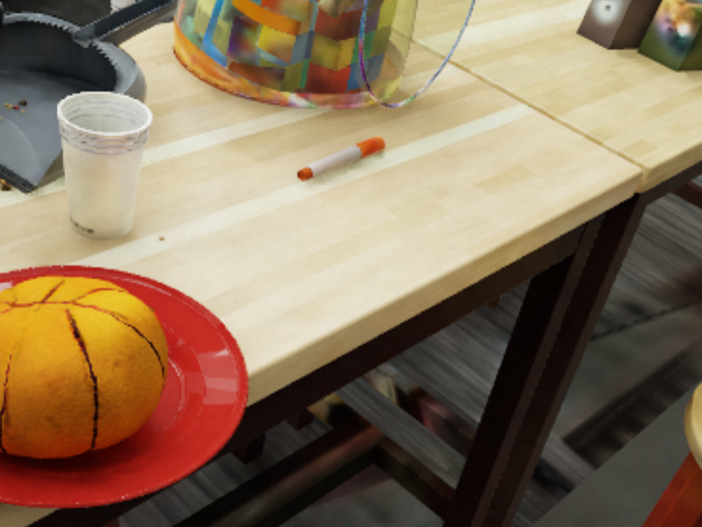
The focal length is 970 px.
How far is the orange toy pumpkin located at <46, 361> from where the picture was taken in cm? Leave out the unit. 62.8
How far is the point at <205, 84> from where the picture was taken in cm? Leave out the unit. 121.0
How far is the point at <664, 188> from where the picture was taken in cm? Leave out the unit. 142.8
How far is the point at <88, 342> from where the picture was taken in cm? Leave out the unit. 64.1
